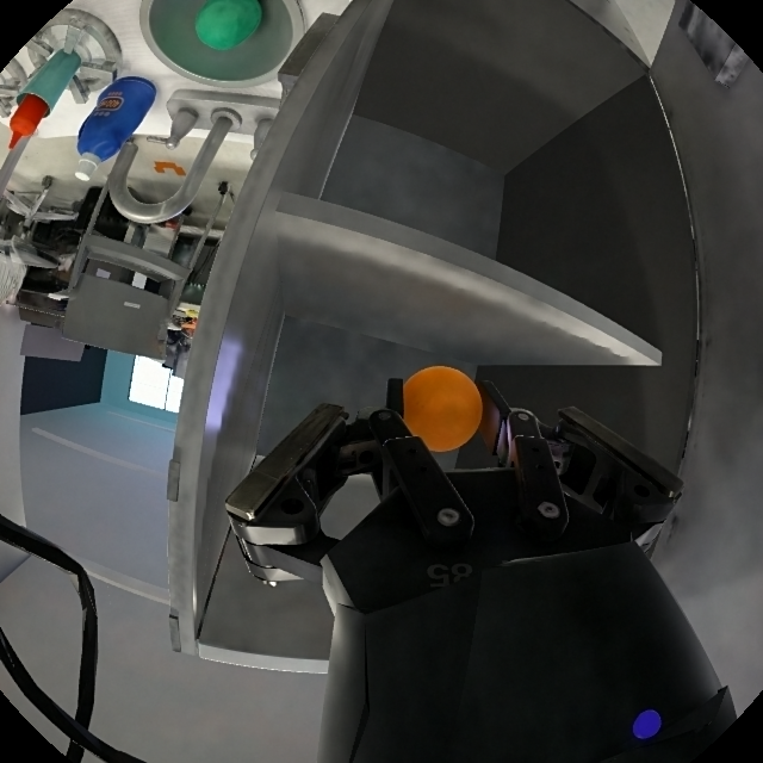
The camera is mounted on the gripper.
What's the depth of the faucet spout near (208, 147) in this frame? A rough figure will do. The faucet spout sits 26 cm from the camera.
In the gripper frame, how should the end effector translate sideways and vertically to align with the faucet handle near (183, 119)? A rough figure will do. In the tool frame, pointing the fingers straight at the faucet handle near (183, 119) calls for a shift of 25 cm to the left and 24 cm up.
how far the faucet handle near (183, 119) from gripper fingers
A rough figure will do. The gap between the jaw tips and the faucet handle near (183, 119) is about 39 cm.
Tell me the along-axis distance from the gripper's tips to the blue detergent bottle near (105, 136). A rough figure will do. Along the tool axis, the blue detergent bottle near (105, 136) sits beyond the tool tip by 11 cm.
